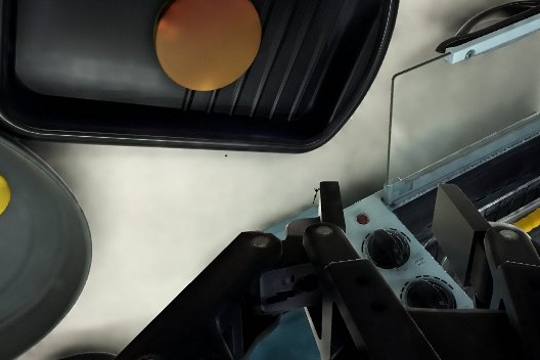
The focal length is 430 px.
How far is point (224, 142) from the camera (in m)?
0.292
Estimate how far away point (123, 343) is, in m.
0.420
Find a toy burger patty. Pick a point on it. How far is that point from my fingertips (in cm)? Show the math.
Where the fingertips would meet: pixel (384, 204), depth ≈ 17.1 cm
Toy burger patty: pixel (223, 39), depth ≈ 26.8 cm
Ahead = object depth - fingertip depth = 26.8 - 17.1 = 9.7 cm
Right of the fingertips ≈ -8.1 cm
Down from the fingertips ≈ -9.3 cm
Distance = √(ahead² + right² + down²) = √(9.7² + (-8.1)² + (-9.3)²) = 15.7 cm
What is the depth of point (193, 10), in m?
0.249
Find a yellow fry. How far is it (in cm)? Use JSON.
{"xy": [539, 214], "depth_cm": 42.1}
